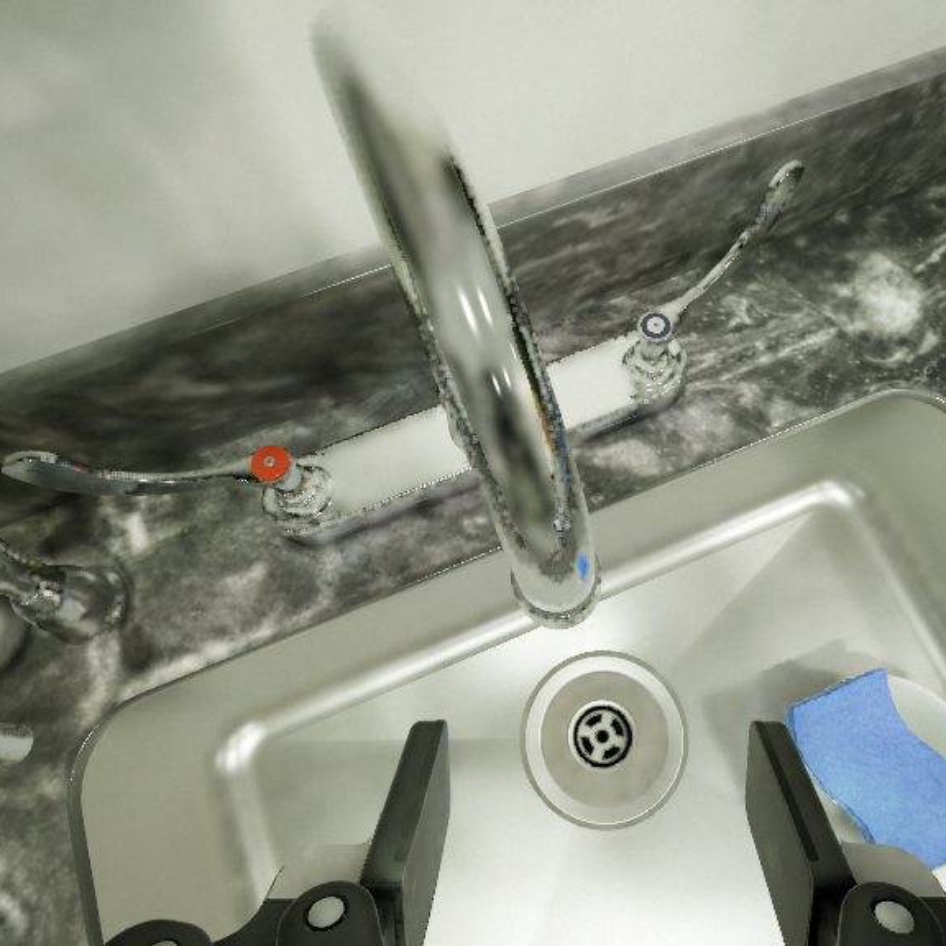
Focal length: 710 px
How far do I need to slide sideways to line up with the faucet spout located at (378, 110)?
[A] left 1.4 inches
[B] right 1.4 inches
[A]
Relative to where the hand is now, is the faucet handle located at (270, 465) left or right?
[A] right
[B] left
[B]
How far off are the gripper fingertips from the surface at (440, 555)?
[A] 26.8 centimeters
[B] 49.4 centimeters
[A]
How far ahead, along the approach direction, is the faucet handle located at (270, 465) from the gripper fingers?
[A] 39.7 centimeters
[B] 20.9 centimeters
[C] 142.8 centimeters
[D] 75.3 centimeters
[B]
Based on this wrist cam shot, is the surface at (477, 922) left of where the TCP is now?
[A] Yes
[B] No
[A]
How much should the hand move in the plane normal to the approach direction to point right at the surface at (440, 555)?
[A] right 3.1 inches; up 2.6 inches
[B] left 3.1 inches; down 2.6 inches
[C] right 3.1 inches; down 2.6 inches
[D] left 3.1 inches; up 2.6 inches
[B]
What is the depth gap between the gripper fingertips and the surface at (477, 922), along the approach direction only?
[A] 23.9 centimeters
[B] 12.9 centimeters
[A]
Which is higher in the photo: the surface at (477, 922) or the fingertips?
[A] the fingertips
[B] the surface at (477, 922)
[A]
